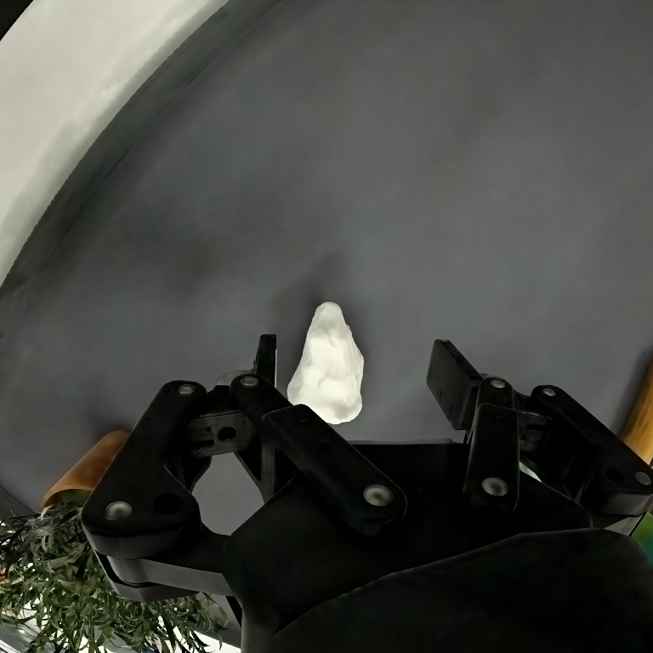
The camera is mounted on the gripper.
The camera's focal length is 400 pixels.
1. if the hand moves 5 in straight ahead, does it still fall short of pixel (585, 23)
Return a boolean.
False
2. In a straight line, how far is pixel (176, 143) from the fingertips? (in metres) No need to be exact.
The gap is 0.14 m.
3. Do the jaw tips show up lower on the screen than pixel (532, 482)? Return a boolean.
False.
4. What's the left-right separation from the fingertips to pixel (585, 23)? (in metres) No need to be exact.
0.16 m to the right, approximately.
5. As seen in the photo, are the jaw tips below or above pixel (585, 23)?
In the photo, the jaw tips are below pixel (585, 23).
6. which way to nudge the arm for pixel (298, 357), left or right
Left, as far as I can tell.
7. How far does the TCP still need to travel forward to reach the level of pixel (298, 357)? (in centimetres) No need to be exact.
6 cm more.
